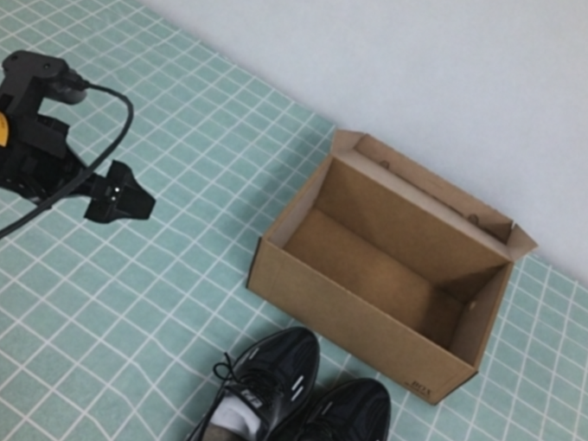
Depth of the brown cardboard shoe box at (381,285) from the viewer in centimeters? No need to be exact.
89

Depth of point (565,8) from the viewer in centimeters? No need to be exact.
77

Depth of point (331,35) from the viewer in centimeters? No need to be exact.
101

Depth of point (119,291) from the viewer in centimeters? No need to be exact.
77

